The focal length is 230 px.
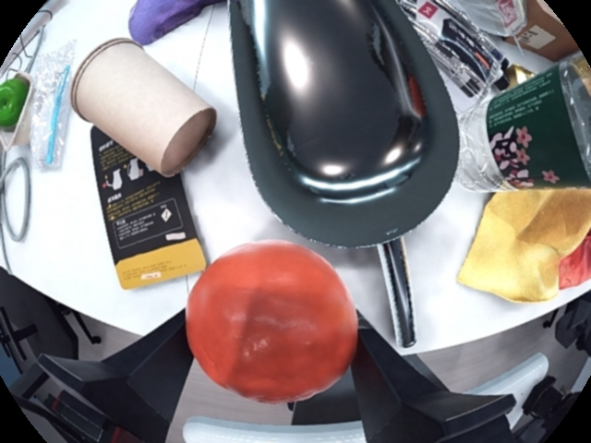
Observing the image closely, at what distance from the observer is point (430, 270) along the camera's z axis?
0.158 m

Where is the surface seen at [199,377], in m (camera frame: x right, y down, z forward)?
(-0.530, 0.868, 0.989)

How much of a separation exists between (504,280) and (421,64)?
7.80 inches

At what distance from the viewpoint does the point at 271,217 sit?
15.9 centimetres

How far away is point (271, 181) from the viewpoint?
0.127 metres

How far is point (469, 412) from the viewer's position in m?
0.029

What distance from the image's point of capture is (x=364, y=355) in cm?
7.4

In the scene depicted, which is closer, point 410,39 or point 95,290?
point 410,39

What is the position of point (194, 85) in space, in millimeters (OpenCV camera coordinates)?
(-83, -112, 152)

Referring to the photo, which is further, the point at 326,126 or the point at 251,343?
the point at 326,126

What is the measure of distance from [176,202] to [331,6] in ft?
0.558

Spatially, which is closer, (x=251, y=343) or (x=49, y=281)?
(x=251, y=343)

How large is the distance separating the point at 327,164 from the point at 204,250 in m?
0.108

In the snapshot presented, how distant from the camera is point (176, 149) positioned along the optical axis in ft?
0.418

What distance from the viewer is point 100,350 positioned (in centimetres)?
101.9

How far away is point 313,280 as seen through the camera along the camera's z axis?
0.255 ft

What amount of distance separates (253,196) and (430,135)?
129 mm
